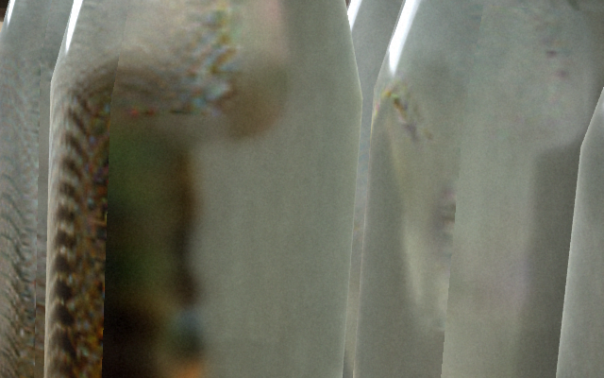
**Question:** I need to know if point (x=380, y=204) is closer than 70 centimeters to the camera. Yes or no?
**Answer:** yes

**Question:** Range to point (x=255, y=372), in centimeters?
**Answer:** approx. 28.7 centimeters

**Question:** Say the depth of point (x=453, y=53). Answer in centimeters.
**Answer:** approx. 29.4 centimeters

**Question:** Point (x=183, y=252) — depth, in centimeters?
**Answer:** approx. 27.7 centimeters

